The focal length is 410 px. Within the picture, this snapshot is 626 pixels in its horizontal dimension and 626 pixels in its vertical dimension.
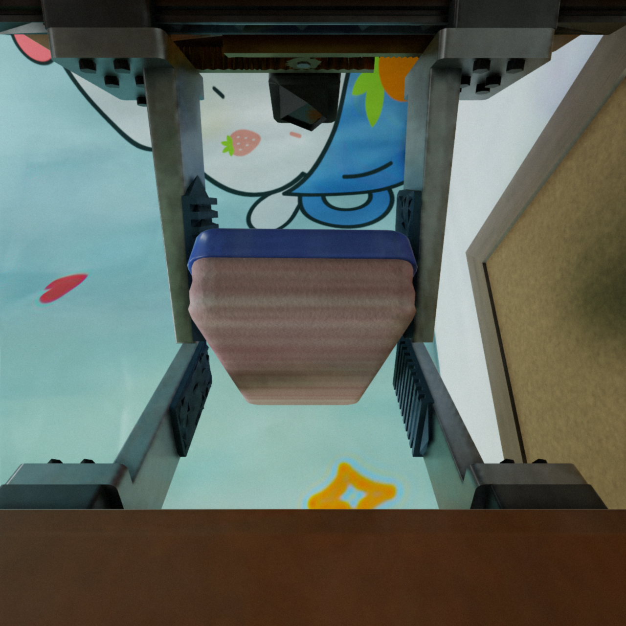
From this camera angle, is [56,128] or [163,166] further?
[56,128]

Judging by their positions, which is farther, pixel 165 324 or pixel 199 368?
pixel 165 324

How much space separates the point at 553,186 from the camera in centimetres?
21.4

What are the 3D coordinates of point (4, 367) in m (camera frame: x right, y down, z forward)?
(-0.326, 0.058, 0.430)

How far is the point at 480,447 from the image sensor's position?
0.335 m

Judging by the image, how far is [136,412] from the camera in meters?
0.425

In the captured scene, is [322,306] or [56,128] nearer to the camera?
[322,306]

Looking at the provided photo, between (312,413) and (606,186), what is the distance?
0.326 metres

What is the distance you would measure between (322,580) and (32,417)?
0.462m

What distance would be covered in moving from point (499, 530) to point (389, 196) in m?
0.512

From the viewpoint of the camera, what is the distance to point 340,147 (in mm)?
568

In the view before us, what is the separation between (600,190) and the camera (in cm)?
17.9

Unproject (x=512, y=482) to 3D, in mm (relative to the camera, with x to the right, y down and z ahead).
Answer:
(46, 39, 93)

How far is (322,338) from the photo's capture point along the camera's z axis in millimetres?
104

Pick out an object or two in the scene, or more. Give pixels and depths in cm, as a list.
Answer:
- eraser (307, 317): 9.2 cm

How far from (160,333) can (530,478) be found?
40.7 centimetres

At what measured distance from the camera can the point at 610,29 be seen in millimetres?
100

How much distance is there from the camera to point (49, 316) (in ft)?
1.457
